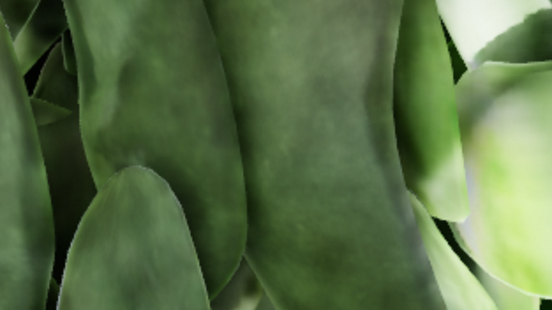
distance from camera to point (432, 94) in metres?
0.100 m

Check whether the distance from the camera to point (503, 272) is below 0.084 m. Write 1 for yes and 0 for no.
0

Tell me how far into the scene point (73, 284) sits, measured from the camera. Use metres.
0.095 m

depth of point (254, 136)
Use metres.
0.101 m

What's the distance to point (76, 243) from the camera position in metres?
0.094 m

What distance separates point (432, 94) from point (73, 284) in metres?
0.058 m

